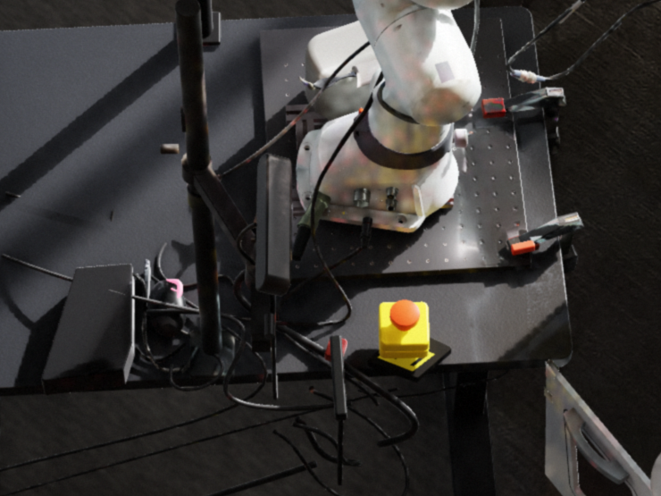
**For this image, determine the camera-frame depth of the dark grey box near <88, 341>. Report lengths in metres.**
The depth at the dark grey box near <88, 341> is 3.30 m.

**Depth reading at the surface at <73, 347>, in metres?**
Along the camera's viewing axis, the surface at <73, 347> is 3.29 m out.

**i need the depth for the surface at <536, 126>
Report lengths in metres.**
The range from the camera to the surface at <536, 126> is 3.52 m.

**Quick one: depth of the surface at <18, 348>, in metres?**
Along the camera's viewing axis, the surface at <18, 348> is 3.34 m out.

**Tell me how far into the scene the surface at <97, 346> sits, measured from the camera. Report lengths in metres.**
The camera sees the surface at <97, 346> at a depth of 3.29 m.

